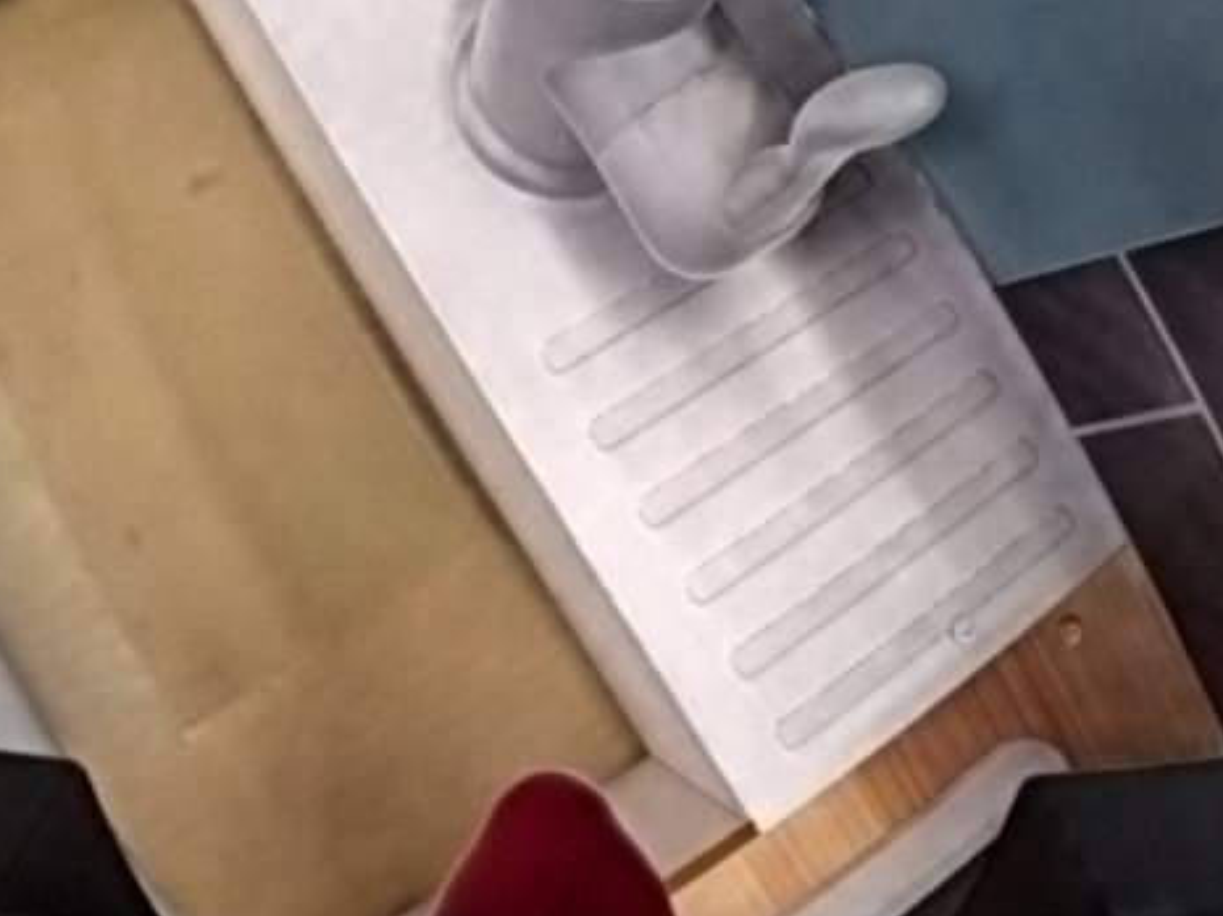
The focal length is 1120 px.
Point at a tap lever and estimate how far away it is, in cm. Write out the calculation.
Pixel: (695, 177)
Edge pixels: (728, 63), (820, 201)
Span in the image = sqrt((820 - 728)^2 + (201 - 63)^2) = 166 px
Physical span ≈ 2.8 cm
Depth = focal length * physical span / span in the image = 1120 * 2.8 / 166 = 18.9 cm
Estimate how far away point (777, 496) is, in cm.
23.2
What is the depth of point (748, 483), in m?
0.23
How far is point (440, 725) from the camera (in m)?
0.31
